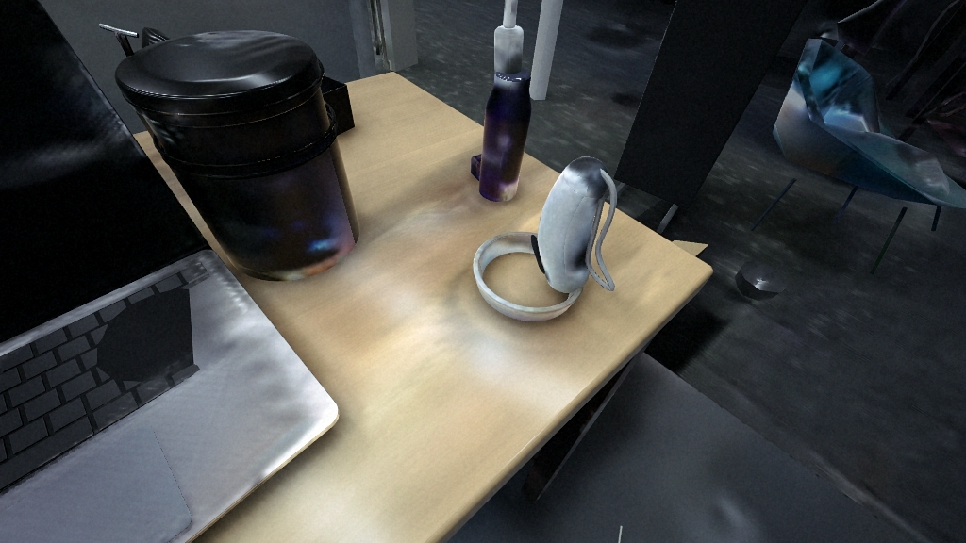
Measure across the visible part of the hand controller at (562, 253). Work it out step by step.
Real size ≈ 12.6 cm
Endpoints: (500, 311), (616, 204)
Size in the image = √((616 − 500)² + (311 − 204)²) = 158 px
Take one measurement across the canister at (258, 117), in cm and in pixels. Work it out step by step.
Real size ≈ 12.4 cm
Endpoints: (173, 172), (322, 77)
Size in the image = √((322 − 173)² + (172 − 77)²) = 177 px
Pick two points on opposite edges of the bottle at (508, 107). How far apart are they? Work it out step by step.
Real size ≈ 16.8 cm
Endpoints: (497, 201), (518, 26)
Size in the image = √((518 − 497)² + (201 − 26)²) = 176 px
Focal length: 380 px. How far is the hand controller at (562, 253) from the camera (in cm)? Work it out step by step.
Distance from the camera = focal length × real size ÷ size in the image = 380 × 12.6 ÷ 158 = 30.3 cm
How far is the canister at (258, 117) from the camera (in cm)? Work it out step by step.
Distance from the camera = focal length × real size ÷ size in the image = 380 × 12.4 ÷ 177 = 26.6 cm
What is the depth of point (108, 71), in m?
0.560
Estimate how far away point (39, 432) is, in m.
0.234
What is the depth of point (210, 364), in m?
0.268
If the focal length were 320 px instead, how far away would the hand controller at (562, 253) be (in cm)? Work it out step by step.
Distance from the camera = focal length × real size ÷ size in the image = 320 × 12.6 ÷ 158 = 25.5 cm
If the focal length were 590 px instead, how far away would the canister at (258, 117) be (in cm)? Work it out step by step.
Distance from the camera = focal length × real size ÷ size in the image = 590 × 12.4 ÷ 177 = 41.3 cm
